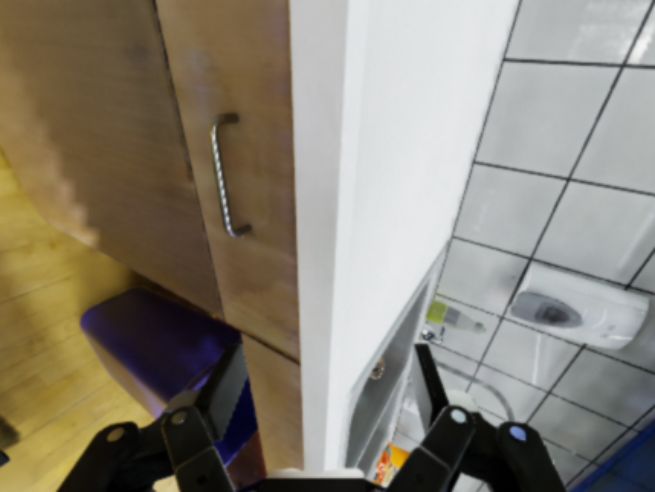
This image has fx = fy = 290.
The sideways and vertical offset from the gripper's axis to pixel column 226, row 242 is 130 mm left and 13 mm down.
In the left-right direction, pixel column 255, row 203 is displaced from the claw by 80 mm left.
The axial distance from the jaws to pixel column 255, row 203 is 151 mm.
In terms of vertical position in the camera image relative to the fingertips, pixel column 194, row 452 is further down.
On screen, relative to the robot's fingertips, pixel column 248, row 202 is higher.
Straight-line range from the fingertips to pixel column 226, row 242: 225 mm.
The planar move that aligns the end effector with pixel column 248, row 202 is 89 mm left and 39 mm up.
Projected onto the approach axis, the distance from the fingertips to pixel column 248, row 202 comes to 156 mm.
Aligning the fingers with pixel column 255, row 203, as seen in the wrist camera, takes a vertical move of 38 mm up.
